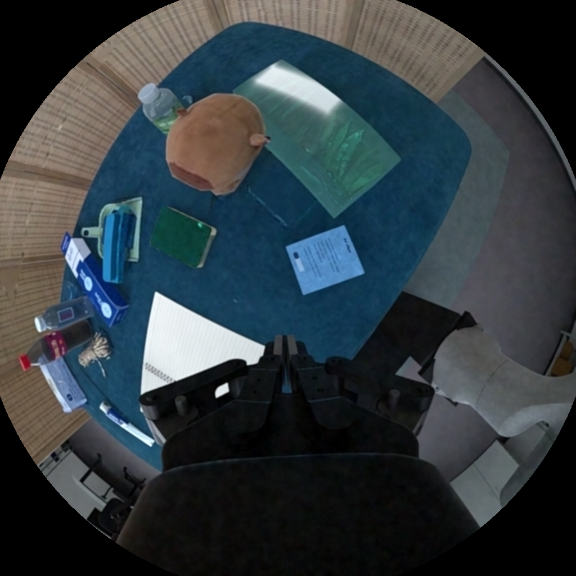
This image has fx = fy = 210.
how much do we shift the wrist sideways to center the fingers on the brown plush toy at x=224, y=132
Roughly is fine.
left by 6 cm
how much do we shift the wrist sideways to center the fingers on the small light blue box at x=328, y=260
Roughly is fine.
right by 6 cm
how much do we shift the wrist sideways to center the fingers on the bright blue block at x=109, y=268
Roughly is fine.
left by 32 cm
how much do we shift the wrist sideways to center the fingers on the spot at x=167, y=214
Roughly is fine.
left by 20 cm
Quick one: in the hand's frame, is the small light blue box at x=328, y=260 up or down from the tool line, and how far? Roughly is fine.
up by 7 cm
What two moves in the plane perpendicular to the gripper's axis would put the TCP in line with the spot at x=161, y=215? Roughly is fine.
left by 21 cm; up by 15 cm
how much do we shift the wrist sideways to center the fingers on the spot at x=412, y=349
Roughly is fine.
right by 30 cm
